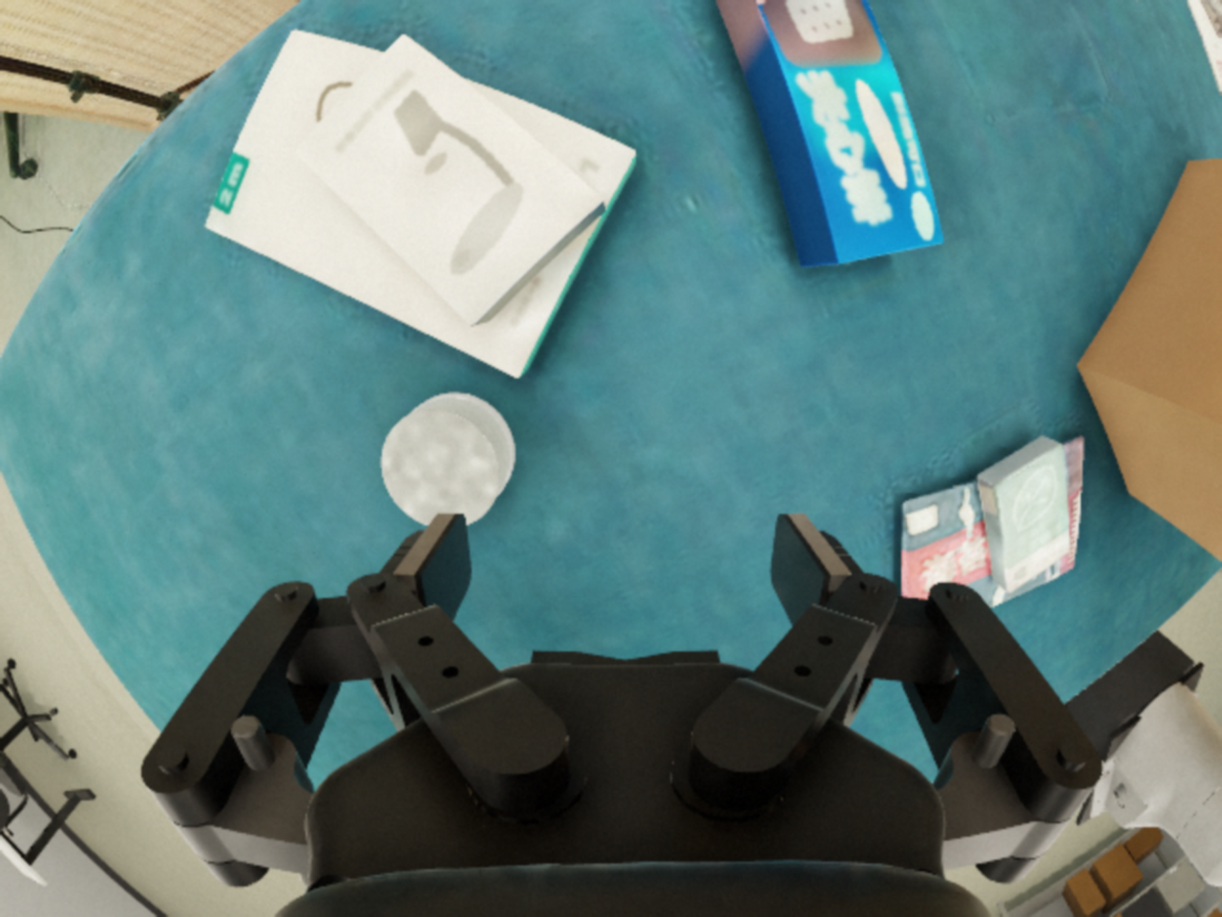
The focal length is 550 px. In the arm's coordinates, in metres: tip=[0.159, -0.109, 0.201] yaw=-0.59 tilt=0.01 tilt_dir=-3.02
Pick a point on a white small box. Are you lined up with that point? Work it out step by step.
White small box: at (447, 153)
Spot straight below the gripper: (620, 430)
Offset right in the picture ≈ -0.065 m
Offset up in the picture ≈ 0.122 m
Picture right, in the arm's axes = (cos(yaw), sin(yaw)) = (cos(-0.59), sin(-0.59)) = (0.831, -0.556)
Picture up, in the arm's axes = (-sin(yaw), cos(yaw)) = (0.556, 0.831)
Move = offset right * picture right + offset up * picture up = -0.065 * (0.831, -0.556) + 0.122 * (0.556, 0.831) = (0.014, 0.138) m
Goal = tip + move = (0.159, -0.109) + (0.014, 0.138) = (0.173, 0.029) m
Length of the move = sqrt(0.014^2 + 0.138^2) = 0.139 m
Lined up (within 0.02 m)? 0.139 >= 0.02, so no
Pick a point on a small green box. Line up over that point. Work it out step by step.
Small green box: at (1039, 526)
Spot straight below the gripper: (620, 430)
Offset right in the picture ≈ 0.240 m
Offset up in the picture ≈ -0.042 m
Picture right, in the arm's axes = (cos(yaw), sin(yaw)) = (cos(-0.59), sin(-0.59)) = (0.831, -0.556)
Picture up, in the arm's axes = (-sin(yaw), cos(yaw)) = (0.556, 0.831)
Move = offset right * picture right + offset up * picture up = 0.240 * (0.831, -0.556) + (-0.042) * (0.556, 0.831) = (0.176, -0.168) m
Goal = tip + move = (0.159, -0.109) + (0.176, -0.168) = (0.335, -0.277) m
Length of the move = sqrt(0.176^2 + (-0.168)^2) = 0.243 m
Already lined up (within 0.02 m)? 0.243 >= 0.02, so no
